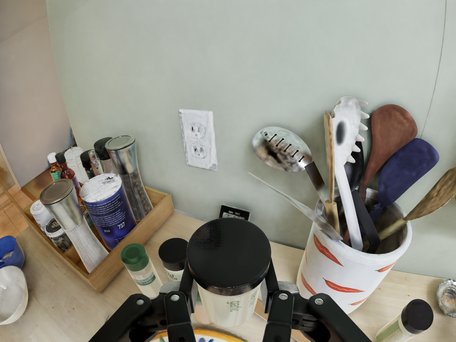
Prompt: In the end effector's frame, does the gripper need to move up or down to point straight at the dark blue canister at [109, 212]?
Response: down

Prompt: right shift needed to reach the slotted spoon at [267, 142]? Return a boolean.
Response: true

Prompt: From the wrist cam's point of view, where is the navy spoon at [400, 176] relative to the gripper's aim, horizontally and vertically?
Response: right 241 millimetres, up 20 millimetres

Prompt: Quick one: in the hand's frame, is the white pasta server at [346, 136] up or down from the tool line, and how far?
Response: up 67 millimetres

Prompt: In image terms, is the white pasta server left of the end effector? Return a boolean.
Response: false

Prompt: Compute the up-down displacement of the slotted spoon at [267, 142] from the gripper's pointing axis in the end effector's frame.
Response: up 51 millimetres

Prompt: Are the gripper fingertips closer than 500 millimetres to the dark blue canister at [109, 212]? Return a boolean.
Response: true

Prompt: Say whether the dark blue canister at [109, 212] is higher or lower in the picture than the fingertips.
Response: higher

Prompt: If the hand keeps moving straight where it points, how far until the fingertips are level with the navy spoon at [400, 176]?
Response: 124 millimetres

